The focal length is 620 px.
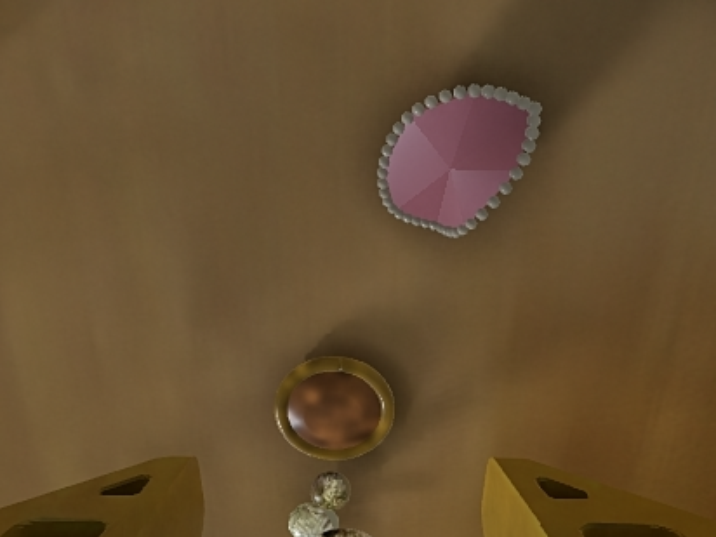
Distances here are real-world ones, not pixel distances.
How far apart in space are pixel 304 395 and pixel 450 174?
2.09 inches

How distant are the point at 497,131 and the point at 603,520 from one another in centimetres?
5.5

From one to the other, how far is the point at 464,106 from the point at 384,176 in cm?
1.9

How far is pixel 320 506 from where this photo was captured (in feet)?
0.42

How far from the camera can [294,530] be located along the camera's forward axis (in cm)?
12.8

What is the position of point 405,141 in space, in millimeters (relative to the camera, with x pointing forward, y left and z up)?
(100, -8, 20)

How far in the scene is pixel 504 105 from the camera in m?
0.09

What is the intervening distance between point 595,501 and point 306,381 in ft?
0.20

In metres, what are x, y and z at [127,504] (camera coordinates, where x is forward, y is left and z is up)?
(0.074, 0.029, -0.029)

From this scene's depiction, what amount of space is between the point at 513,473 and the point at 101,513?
5.4 cm

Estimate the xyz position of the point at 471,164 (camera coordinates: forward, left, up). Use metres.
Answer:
(0.099, -0.018, 0.016)

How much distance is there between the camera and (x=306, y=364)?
0.399ft

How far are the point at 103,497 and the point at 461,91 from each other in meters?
0.07

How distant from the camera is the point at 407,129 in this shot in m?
0.10

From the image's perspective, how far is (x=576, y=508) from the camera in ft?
0.25

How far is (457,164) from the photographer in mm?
100

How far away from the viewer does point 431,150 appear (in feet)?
0.33

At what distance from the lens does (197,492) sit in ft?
0.30
